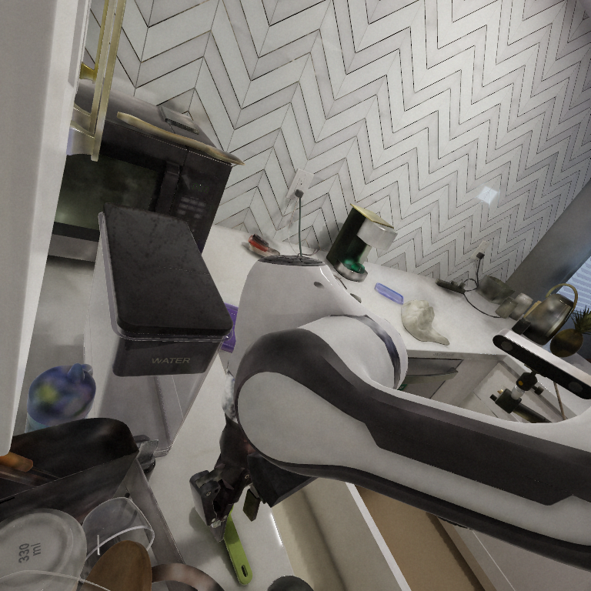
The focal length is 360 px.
[request] please estimate depth for the surface at (445, 399)
[reply] ~164 cm
[request] The dispenser lid at pixel (156, 302) further away than the green scoop at pixel (234, 542)?
[reply] No
[request] Which one is farther, camera-wise: the surface at (221, 193) or the coffee maker at pixel (351, 249)?
[reply] The coffee maker at pixel (351, 249)
